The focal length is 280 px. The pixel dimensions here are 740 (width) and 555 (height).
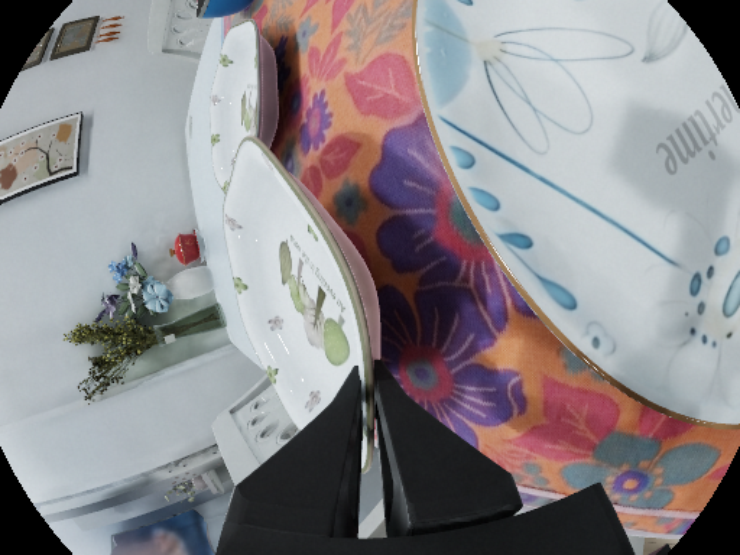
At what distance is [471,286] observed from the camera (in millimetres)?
122

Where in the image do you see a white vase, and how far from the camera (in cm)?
(197, 279), 72.3 cm

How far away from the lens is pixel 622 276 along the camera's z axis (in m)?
0.062

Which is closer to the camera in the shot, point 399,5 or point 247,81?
point 399,5

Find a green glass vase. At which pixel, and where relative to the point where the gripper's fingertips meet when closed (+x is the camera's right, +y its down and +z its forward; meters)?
(192, 324), offset (-0.518, 0.098, 0.590)

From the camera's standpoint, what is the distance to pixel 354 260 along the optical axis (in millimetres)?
99

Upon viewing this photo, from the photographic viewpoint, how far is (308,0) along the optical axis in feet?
0.465

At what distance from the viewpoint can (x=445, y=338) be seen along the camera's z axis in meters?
0.141

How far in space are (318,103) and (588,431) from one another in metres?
0.249

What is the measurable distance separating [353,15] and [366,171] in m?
0.108

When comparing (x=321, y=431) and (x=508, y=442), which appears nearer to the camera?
(x=321, y=431)

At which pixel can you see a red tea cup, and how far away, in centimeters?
(185,244), 69.9 centimeters

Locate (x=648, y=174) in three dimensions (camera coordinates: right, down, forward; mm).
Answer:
(85, -31, 51)

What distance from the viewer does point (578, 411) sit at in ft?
0.292

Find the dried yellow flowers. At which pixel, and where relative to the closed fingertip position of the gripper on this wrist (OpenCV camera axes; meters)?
(136, 338), offset (-0.673, 0.138, 0.487)

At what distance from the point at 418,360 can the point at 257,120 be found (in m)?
0.195

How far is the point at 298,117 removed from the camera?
0.191 metres

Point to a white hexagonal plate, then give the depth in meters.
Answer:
[282,298], 0.216 meters

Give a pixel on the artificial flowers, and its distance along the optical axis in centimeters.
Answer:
[162, 297], 64.0 centimeters

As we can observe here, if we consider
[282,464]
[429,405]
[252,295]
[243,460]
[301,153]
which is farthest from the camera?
[243,460]

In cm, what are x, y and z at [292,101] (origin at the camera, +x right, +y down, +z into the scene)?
(-6.3, -14.3, 19.2)

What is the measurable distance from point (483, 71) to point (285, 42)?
0.674 ft

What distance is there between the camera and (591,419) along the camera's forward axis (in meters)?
0.084
